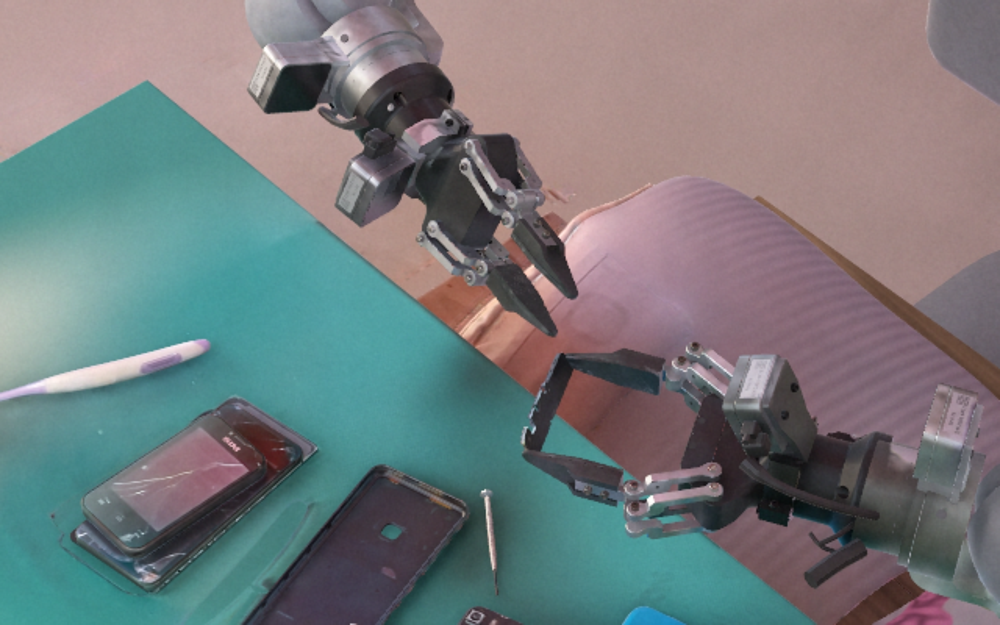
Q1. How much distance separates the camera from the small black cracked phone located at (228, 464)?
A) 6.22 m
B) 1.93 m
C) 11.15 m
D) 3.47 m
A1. B)

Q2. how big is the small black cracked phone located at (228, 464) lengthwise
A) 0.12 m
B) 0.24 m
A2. A)

